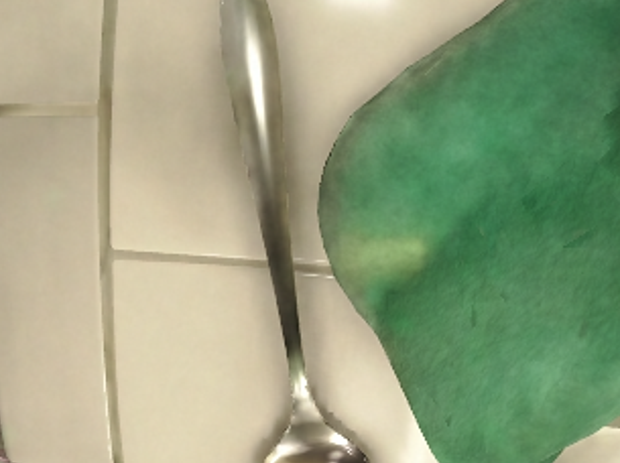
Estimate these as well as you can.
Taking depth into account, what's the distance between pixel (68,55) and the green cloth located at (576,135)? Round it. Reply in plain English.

The actual distance between pixel (68,55) and the green cloth located at (576,135) is close to 14 centimeters.

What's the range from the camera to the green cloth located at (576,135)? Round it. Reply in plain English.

The distance from the camera to the green cloth located at (576,135) is 16 centimeters.

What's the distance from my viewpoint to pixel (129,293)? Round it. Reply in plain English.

Pixel (129,293) sits 19 centimeters from the camera.

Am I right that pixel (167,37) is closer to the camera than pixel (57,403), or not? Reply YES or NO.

YES.

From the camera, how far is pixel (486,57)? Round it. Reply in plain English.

Looking through the camera, pixel (486,57) is about 16 centimeters away.

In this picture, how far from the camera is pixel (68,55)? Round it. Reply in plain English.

The z-distance from the camera to pixel (68,55) is 17 centimeters.

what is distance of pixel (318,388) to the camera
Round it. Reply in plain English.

From the viewpoint of this photo, pixel (318,388) is 19 centimeters away.

